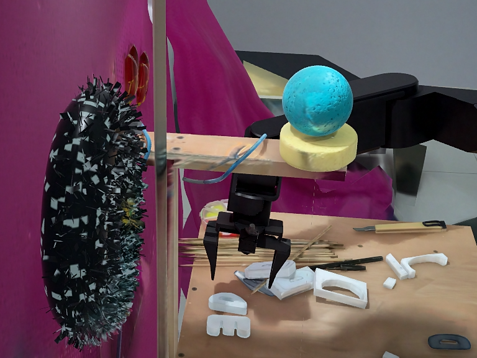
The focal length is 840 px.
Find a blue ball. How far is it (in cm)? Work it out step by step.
Pixel: (323, 102)
Endpoints: (281, 100), (352, 100)
Span in pixels = 352 - 281 = 71 px
Actual span ≈ 8.8 cm
Depth = focal length · actual span / span in pixels = 840 · 8.8 / 71 = 104.1 cm
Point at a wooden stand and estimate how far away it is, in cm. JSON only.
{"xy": [218, 157], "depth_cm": 106.7}
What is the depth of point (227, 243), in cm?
152.6
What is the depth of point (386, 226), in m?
1.585
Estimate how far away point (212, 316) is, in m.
1.327
